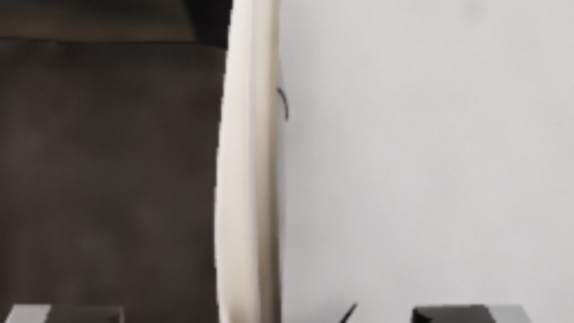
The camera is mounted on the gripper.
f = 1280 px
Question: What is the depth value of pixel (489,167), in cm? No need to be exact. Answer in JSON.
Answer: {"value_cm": 38}

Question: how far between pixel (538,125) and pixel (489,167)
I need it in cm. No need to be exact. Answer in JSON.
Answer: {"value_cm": 2}

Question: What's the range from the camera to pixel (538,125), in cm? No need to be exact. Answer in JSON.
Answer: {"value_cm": 38}

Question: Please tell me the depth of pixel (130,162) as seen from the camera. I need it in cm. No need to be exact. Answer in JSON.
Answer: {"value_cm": 38}

